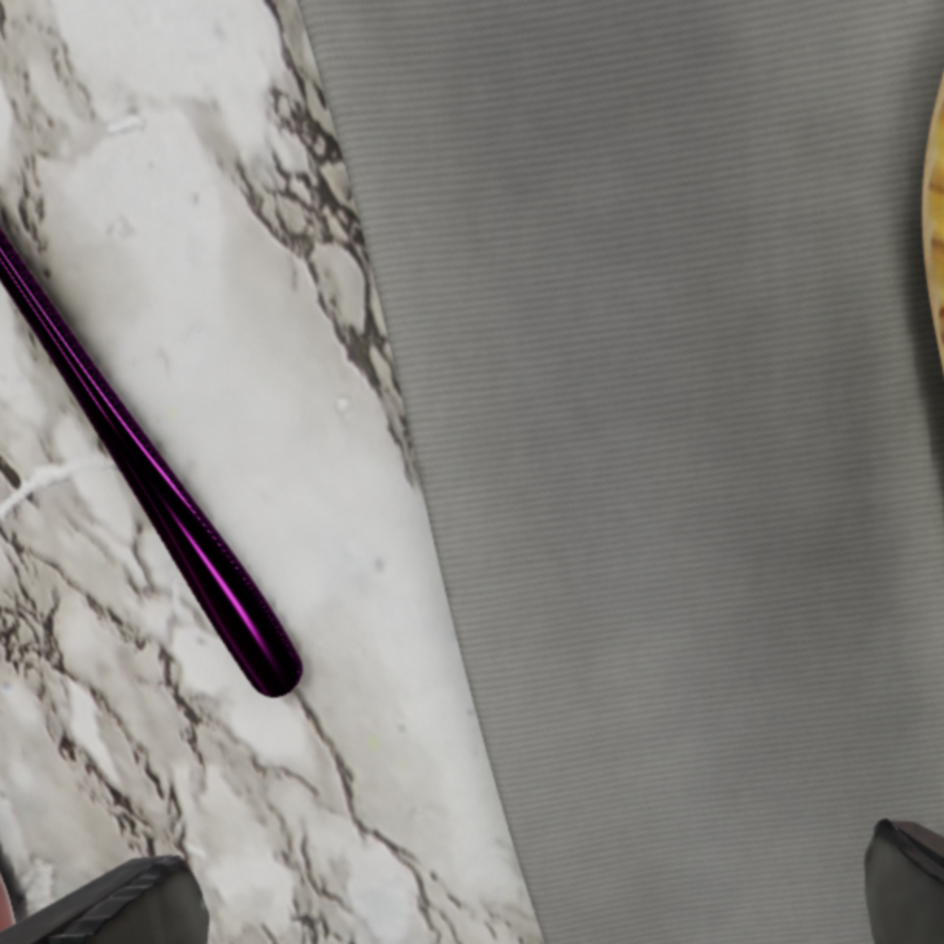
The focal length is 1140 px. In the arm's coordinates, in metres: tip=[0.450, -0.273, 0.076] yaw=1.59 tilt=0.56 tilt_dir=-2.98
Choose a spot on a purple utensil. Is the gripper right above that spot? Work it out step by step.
Purple utensil: at (205, 571)
Where the gripper would land: (570, 672)
Gap right in the image ≈ -0.068 m
Gap up in the image ≈ 0.020 m
Image right, in the arm's axes = (cos(yaw), sin(yaw)) = (cos(1.59), sin(1.59)) = (-0.019, 1.000)
Image up, in the arm's axes = (-sin(yaw), cos(yaw)) = (-1.000, -0.019)
Move = gap right × image right + gap up × image up = -0.068 × (-0.019, 1.000) + 0.020 × (-1.000, -0.019) = (-0.019, -0.068) m
Target = tip + move = (0.450, -0.273) + (-0.019, -0.068) = (0.431, -0.341) m
Length of the move = √((-0.019)² + (-0.068)²) = 0.071 m
Lined up (within 0.02 m)? 0.071 ≥ 0.02, so no
